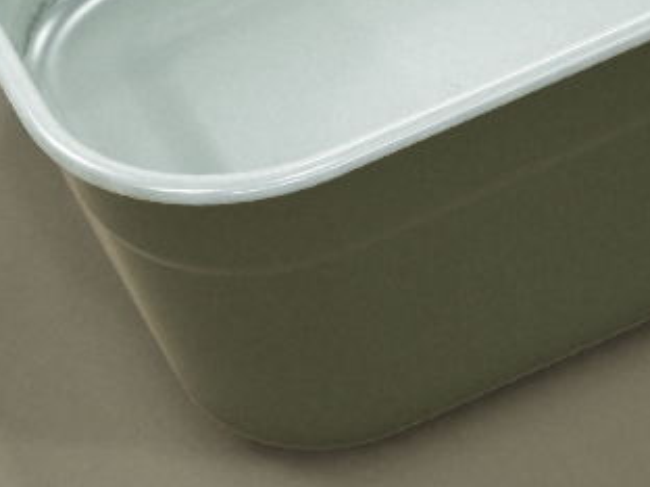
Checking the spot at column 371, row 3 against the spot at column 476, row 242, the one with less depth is the spot at column 476, row 242.
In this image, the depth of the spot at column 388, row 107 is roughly 0.487 metres.
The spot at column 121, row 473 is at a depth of 0.450 metres.
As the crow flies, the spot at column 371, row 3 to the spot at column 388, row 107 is 0.023 metres.
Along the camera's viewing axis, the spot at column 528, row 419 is 0.444 metres out.
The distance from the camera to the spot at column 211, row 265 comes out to 0.412 metres.
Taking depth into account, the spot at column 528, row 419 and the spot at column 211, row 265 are 0.055 metres apart.
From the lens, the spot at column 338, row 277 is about 0.415 metres away.
